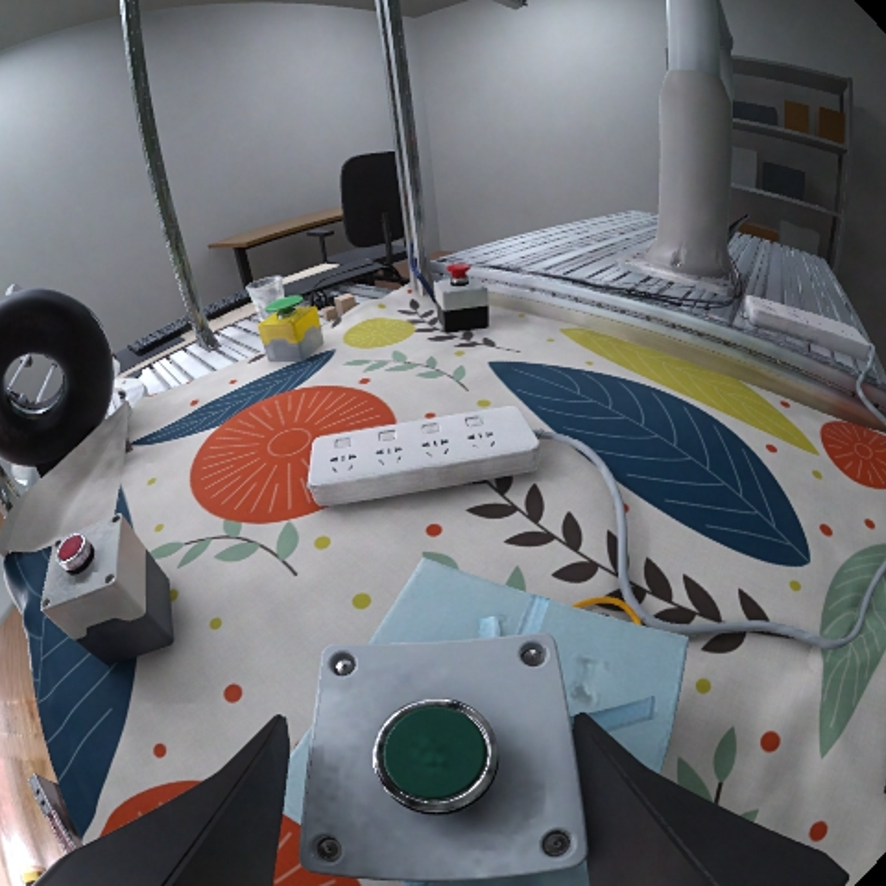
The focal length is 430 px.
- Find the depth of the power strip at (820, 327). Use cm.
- approx. 38.3 centimetres
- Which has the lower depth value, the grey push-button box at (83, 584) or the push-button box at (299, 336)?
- the grey push-button box
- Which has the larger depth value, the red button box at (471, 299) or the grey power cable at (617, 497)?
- the red button box
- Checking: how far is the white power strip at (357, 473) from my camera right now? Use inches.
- approx. 14.1 inches
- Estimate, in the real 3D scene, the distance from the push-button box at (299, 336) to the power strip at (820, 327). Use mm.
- approx. 753 millimetres
